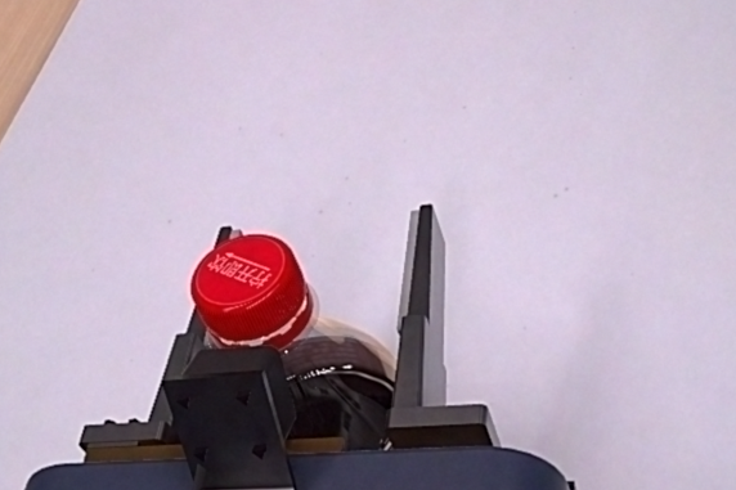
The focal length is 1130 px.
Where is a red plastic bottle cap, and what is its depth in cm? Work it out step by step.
Pixel: (259, 292)
Edge pixels: (199, 312), (298, 263)
Span in the image = sqrt((298 - 199)^2 + (312 - 263)^2) = 110 px
True span: about 2.9 cm
Depth = focal length * true span / span in the image = 1130 * 2.9 / 110 = 29.8 cm
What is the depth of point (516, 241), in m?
0.46
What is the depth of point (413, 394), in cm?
30.8
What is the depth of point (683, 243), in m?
0.44
